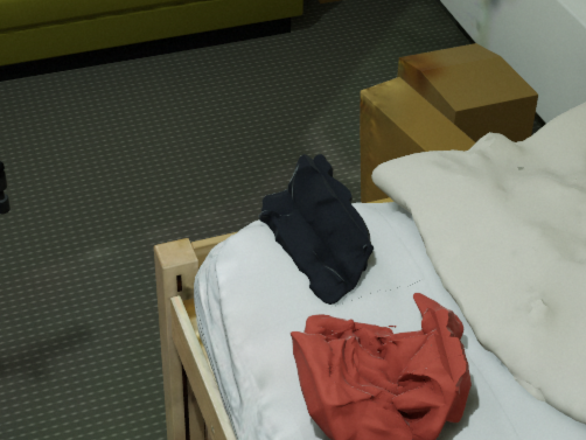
What distance is there between the red cloth seen at x=342, y=372 and the spot at x=553, y=304? Report lengths in cm. -> 34 centimeters
Depth order question: does the spot at x=25, y=353 come after the spot at x=434, y=259 going away from the camera? Answer yes or no. -> yes
In three-dimensional space, how far apart are the spot at x=559, y=154 and the spot at x=35, y=392? Report lengths in cm. -> 172 centimeters
